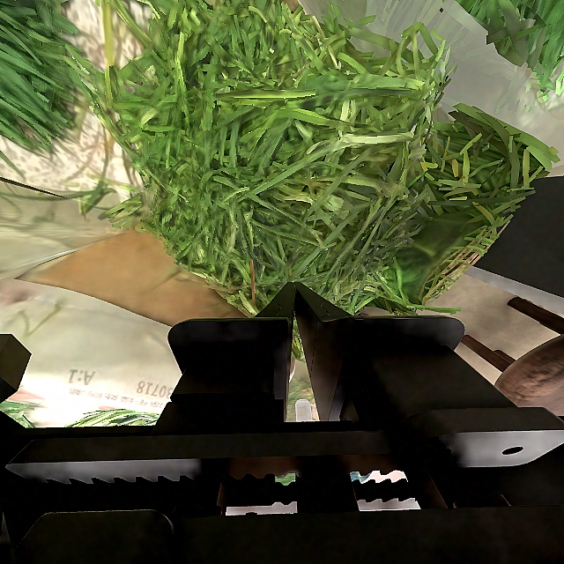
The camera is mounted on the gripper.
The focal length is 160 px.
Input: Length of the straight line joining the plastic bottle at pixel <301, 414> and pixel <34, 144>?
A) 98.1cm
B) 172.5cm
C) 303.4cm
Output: A) 98.1cm
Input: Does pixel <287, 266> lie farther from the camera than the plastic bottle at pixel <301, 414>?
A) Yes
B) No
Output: B) No
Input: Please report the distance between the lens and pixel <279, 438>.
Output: 2.9cm
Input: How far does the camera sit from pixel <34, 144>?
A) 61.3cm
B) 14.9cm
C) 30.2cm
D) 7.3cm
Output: C) 30.2cm
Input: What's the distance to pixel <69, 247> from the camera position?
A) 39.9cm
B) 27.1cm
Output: B) 27.1cm
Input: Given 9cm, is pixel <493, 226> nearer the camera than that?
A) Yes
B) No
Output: B) No
